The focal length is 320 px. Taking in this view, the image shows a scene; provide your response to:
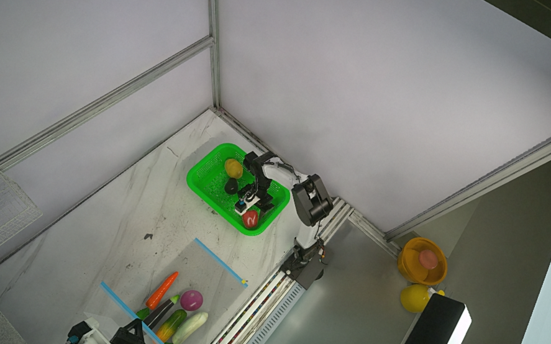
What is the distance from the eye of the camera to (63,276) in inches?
44.36

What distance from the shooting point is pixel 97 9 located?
81.0cm

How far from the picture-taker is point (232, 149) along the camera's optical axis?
1348 mm

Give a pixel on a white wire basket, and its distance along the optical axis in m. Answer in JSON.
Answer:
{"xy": [5, 176], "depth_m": 0.894}

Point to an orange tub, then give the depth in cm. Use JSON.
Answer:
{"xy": [419, 258], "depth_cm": 121.5}

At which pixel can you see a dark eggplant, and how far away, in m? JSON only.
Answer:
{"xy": [154, 315], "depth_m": 1.071}

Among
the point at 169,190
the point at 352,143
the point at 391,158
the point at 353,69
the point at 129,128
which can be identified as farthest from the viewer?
the point at 169,190

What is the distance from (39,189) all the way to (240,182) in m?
0.690

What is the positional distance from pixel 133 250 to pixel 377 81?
1.013 metres

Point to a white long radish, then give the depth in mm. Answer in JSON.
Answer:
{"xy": [186, 332], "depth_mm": 1056}

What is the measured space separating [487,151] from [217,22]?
0.950 metres

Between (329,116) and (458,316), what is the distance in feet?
2.723

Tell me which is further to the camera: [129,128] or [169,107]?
[169,107]

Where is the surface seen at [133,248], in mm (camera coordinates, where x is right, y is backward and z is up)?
(-520, -1199, -278)

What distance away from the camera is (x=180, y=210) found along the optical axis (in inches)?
50.67

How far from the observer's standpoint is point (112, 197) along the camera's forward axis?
1.274 meters

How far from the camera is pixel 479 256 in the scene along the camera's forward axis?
222.1cm

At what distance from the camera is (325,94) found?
102.7 centimetres

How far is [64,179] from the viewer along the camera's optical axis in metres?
1.143

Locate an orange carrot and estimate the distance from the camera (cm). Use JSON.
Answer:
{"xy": [163, 289], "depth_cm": 111.9}

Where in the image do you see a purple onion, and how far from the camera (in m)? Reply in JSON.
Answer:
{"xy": [192, 298], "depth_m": 1.093}

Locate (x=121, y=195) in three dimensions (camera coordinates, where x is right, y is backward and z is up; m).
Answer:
(-0.600, -1.281, -0.093)

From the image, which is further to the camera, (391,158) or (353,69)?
(391,158)
